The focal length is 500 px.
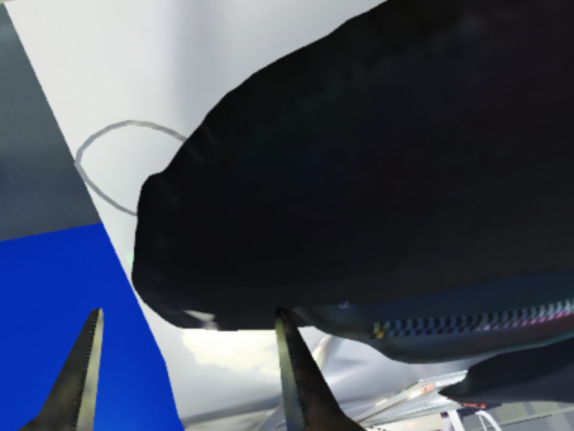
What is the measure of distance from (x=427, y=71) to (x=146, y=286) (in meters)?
0.098

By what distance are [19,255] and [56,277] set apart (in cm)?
11.8

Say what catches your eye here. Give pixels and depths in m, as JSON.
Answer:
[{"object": "black zippered bag", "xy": [382, 153], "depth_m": 0.095}]

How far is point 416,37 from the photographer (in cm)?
7.9

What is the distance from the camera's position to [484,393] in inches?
18.95

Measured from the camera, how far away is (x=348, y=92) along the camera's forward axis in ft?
0.279

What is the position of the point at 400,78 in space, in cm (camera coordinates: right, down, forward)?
(1.7, -2.2, 8.4)

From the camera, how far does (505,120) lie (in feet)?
0.307

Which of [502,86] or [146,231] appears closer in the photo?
[502,86]

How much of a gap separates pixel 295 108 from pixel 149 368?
1.048 m

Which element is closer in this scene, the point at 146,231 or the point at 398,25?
the point at 398,25

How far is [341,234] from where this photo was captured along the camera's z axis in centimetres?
11.7

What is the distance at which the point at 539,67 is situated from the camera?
8.6cm

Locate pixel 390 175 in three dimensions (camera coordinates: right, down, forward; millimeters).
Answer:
(18, -8, 100)

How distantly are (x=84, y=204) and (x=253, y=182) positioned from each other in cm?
97.8

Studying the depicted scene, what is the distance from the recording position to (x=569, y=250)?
0.558ft

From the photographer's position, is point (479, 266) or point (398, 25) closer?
point (398, 25)

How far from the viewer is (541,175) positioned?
11.3cm
